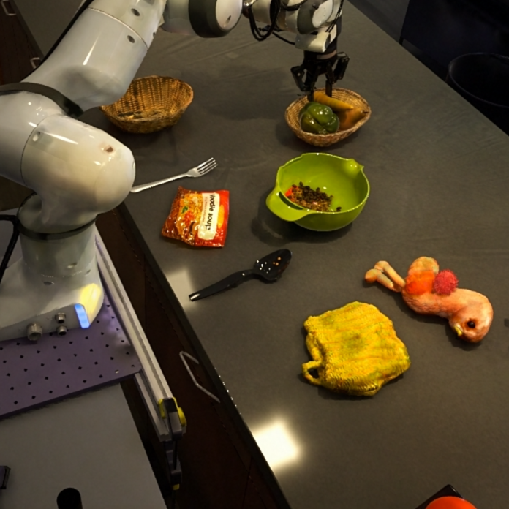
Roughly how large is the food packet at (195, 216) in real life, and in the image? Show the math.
Actual size: about 11.6 cm
Edges: (169, 214), (228, 220)
Size in pixels = sqrt((228 - 169)^2 + (220 - 214)^2) = 59 px
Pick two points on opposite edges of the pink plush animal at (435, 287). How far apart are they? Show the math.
Actual size: about 9.5 cm
Edges: (419, 314), (447, 269)
Size in pixels = sqrt((447 - 419)^2 + (314 - 269)^2) = 53 px
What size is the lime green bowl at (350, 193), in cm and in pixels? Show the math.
Actual size: about 18.9 cm
Edges: (277, 175), (364, 205)
Size in pixels = sqrt((364 - 277)^2 + (205 - 175)^2) = 92 px
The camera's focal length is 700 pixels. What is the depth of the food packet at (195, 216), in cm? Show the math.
Depth = focal length * actual size / size in pixels = 700 * 11.6 / 59 = 137.6 cm
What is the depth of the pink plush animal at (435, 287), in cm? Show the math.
Depth = focal length * actual size / size in pixels = 700 * 9.5 / 53 = 125.5 cm
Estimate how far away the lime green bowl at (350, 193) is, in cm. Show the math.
Depth = focal length * actual size / size in pixels = 700 * 18.9 / 92 = 143.8 cm
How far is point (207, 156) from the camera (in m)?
1.563
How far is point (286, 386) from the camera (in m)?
1.146
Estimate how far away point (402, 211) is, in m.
1.488
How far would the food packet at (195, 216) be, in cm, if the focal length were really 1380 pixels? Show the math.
Depth = focal length * actual size / size in pixels = 1380 * 11.6 / 59 = 271.3 cm
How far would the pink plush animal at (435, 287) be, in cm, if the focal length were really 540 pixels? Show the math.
Depth = focal length * actual size / size in pixels = 540 * 9.5 / 53 = 96.8 cm
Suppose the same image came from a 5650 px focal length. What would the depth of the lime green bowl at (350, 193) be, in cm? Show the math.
Depth = focal length * actual size / size in pixels = 5650 * 18.9 / 92 = 1160.7 cm
